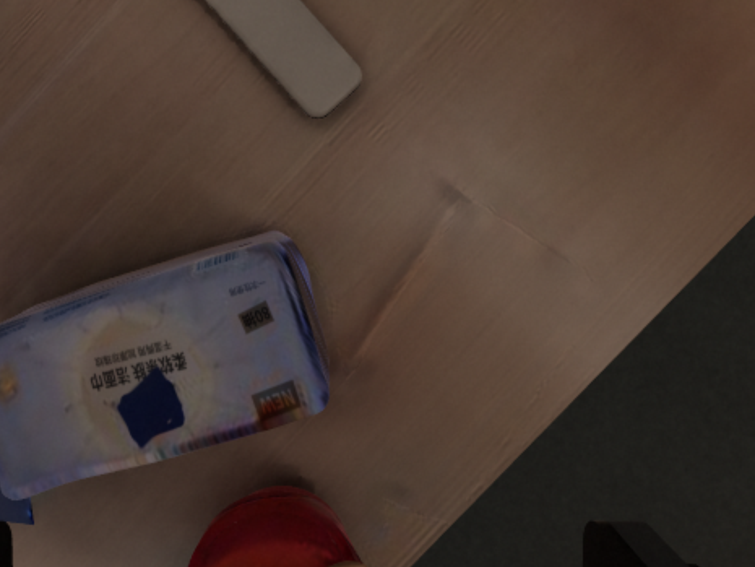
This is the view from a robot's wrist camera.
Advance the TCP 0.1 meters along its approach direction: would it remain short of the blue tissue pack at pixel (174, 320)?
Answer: yes
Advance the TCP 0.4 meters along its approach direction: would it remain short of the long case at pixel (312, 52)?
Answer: no
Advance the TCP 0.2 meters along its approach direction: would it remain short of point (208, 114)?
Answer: yes
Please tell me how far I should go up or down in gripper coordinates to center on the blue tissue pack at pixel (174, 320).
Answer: 1.4 centimeters down
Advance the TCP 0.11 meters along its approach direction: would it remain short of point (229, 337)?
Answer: yes
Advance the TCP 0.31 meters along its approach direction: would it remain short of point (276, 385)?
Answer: no
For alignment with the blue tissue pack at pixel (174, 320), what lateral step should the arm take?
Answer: 7.9 centimeters to the left
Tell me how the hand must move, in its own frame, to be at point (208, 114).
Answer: 7.7 centimeters to the left, 10.9 centimeters up, 29.7 centimeters forward
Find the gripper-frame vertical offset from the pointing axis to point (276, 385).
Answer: 4.7 centimeters down
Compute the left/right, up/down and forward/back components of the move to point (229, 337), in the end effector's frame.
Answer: 4.9 centimeters to the left, 2.2 centimeters down, 21.4 centimeters forward
